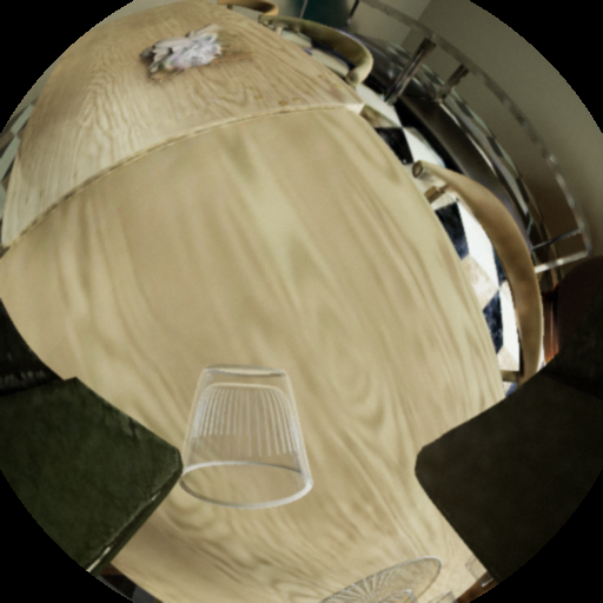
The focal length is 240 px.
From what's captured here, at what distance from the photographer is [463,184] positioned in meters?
0.302

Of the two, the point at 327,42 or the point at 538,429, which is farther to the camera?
the point at 327,42

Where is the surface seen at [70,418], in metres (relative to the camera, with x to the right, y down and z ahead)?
(-0.046, 0.023, 0.027)

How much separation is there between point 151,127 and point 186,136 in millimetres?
54

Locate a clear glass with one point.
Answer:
(225, 445)

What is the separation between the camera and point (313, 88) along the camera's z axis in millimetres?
263

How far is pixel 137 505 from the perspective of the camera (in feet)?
0.119

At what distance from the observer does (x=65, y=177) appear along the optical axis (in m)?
0.155

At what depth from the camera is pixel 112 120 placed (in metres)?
0.179

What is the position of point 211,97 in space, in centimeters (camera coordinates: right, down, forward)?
(-12.0, -27.3, 21.8)

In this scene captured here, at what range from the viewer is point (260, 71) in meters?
0.249

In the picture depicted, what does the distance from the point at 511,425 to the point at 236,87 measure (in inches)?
15.99

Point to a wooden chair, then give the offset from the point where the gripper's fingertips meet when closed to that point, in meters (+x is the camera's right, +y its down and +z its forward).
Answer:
[356, 53], offset (0.136, -0.656, 0.274)

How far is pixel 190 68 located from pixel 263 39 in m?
0.218

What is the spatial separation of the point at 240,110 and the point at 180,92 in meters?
0.108

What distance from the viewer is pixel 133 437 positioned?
0.045 m

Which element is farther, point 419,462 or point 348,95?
point 348,95

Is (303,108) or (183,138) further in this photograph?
(303,108)

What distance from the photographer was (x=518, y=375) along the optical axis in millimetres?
300
